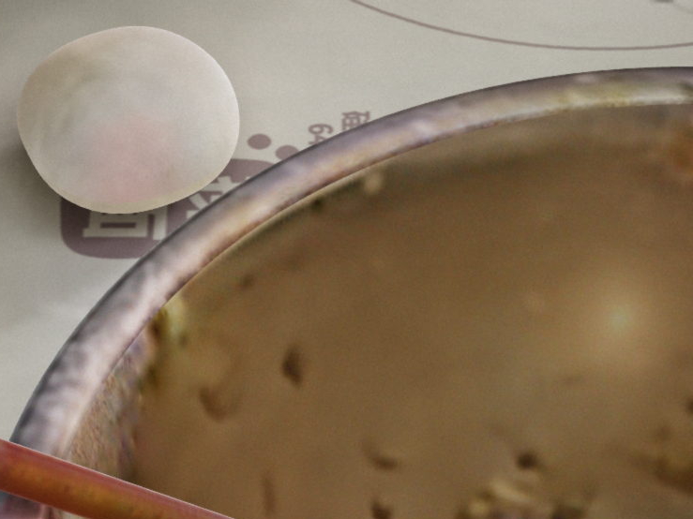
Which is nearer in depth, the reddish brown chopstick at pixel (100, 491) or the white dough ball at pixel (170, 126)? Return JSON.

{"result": "reddish brown chopstick"}

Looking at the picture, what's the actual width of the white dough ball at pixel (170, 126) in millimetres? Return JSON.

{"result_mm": 59}

